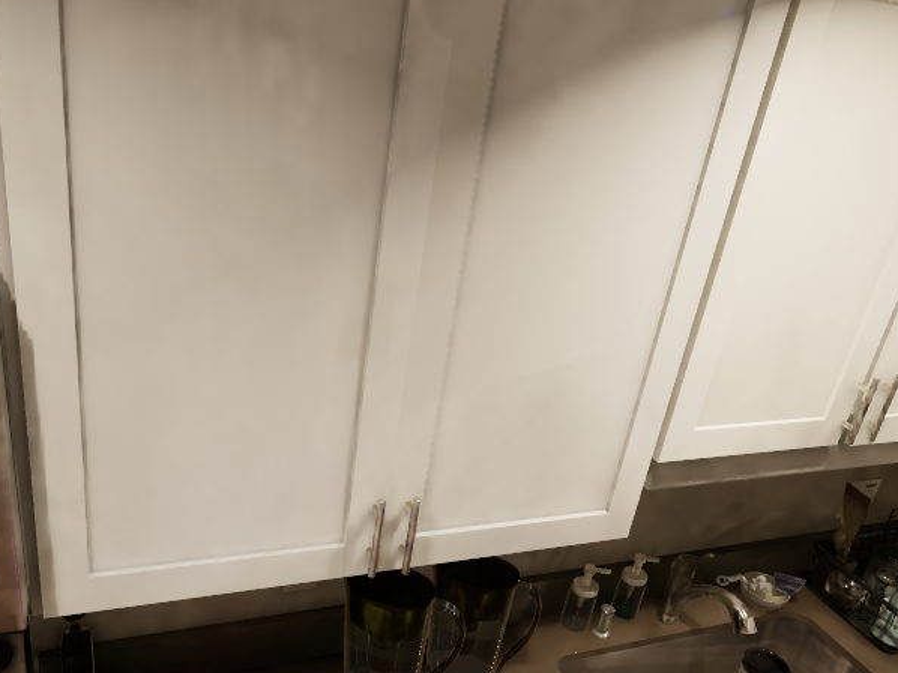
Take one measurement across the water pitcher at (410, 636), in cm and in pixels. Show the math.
Real size: about 23.6 cm
Edge pixels: (343, 638), (465, 636)
Apparent size = sqrt((465 - 343)^2 + (638 - 636)^2) = 122 px
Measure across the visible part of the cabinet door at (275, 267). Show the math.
Real size: about 44.9 cm
Edge pixels: (13, 267), (420, 267)
Apparent size = 420 - 13 = 407 px
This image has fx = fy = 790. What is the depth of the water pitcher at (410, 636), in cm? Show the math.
Distance from the camera = focal length * real size / apparent size = 790 * 23.6 / 122 = 152.8 cm
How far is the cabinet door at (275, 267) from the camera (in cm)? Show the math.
Distance from the camera = focal length * real size / apparent size = 790 * 44.9 / 407 = 87.2 cm
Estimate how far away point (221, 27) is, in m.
0.79
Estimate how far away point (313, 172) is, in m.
0.89
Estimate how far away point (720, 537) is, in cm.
198.3
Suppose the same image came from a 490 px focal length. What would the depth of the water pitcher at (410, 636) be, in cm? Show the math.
Distance from the camera = focal length * real size / apparent size = 490 * 23.6 / 122 = 94.8 cm
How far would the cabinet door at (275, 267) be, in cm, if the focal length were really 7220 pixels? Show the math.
Distance from the camera = focal length * real size / apparent size = 7220 * 44.9 / 407 = 796.5 cm
